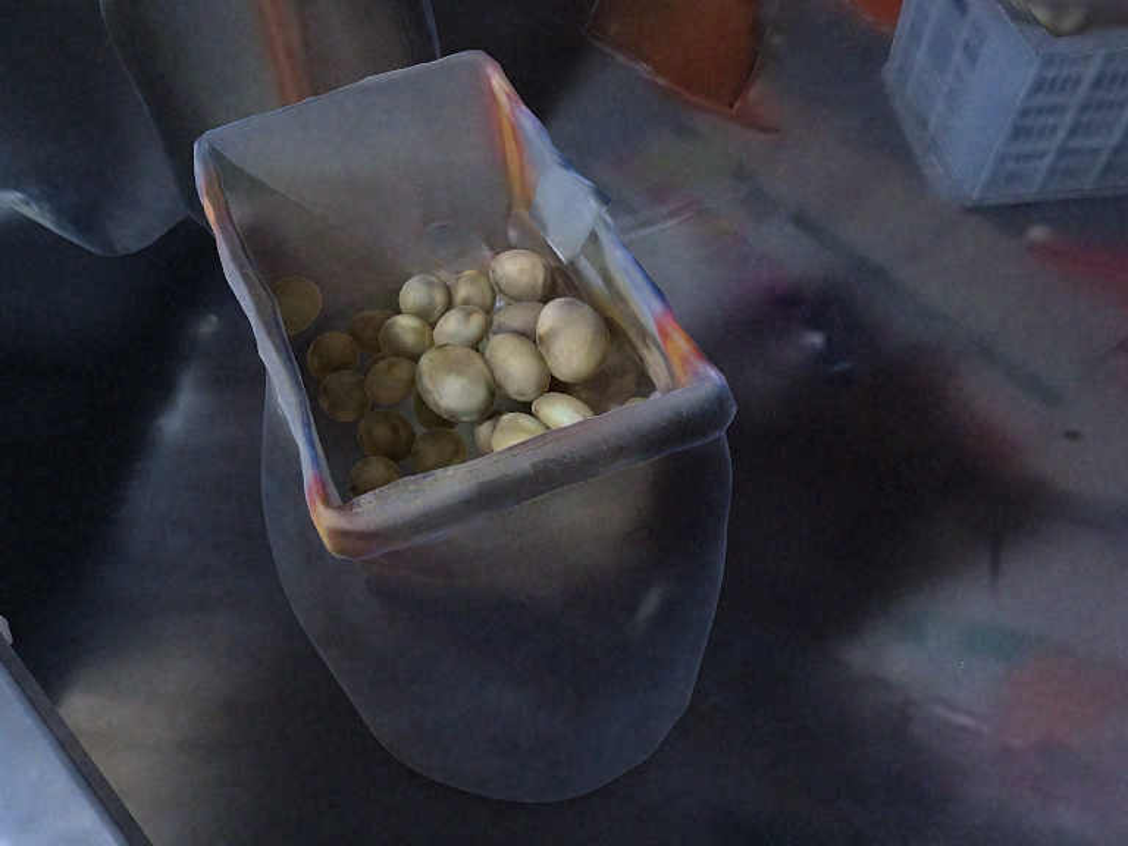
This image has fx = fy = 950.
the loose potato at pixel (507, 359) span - 1.9 inches
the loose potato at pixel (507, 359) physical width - 1.3 inches
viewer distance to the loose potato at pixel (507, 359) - 23.4 inches
